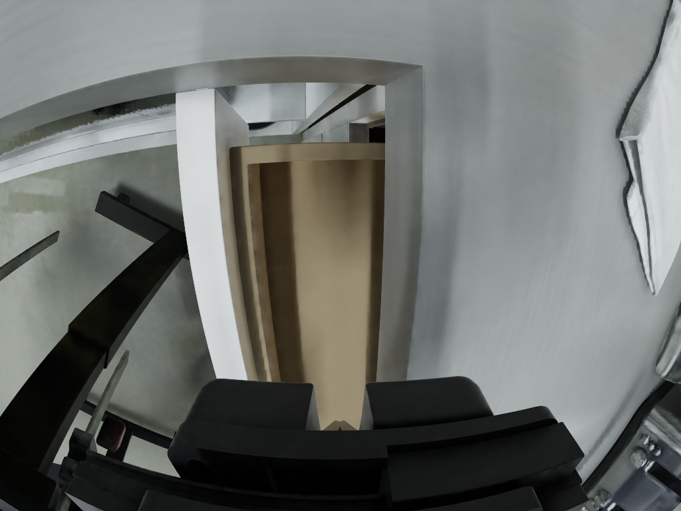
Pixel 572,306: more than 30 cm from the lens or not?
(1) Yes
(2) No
2

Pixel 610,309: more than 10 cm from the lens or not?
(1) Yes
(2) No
1

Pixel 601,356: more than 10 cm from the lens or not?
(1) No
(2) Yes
2

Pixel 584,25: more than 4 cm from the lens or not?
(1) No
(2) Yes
2

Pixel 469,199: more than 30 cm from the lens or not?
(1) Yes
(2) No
2

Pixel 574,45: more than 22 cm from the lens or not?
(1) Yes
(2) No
2

